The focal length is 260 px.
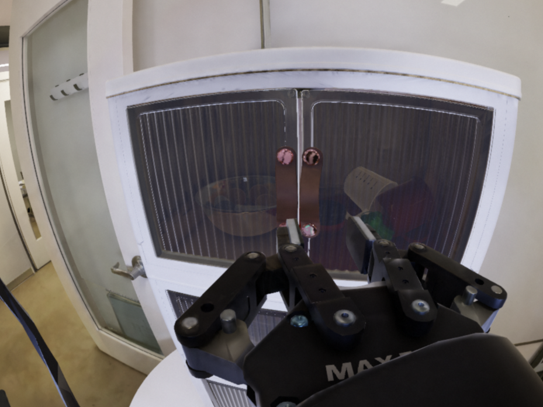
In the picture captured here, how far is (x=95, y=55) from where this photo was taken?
56.9cm

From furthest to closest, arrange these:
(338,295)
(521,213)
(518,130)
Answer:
1. (521,213)
2. (518,130)
3. (338,295)

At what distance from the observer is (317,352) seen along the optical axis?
6.5 centimetres

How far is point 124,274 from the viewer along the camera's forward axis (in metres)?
0.780

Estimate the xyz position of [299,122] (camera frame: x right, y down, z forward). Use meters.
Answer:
(0.056, -0.160, 0.497)

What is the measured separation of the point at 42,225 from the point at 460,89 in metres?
1.606

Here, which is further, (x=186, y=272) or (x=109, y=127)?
(x=109, y=127)

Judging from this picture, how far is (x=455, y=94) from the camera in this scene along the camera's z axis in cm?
18.2

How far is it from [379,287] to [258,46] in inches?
27.54

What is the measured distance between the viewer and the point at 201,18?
2.016ft

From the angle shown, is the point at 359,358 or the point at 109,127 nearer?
the point at 359,358

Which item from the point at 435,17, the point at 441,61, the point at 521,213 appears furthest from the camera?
the point at 521,213

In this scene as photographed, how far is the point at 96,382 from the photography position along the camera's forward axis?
115.2 cm

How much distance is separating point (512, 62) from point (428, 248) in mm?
790

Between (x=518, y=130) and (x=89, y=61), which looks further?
(x=89, y=61)

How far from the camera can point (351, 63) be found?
0.633 feet

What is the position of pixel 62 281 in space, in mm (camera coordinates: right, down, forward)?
(-1235, 457, 1150)

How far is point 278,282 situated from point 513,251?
3.198ft

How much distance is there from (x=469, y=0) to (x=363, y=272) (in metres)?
0.803

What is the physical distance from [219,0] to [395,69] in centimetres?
66.4

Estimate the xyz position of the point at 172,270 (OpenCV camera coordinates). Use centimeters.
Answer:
(-13.7, 9.3, 33.8)

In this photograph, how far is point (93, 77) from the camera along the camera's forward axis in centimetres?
60.0

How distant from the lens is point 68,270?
1088mm
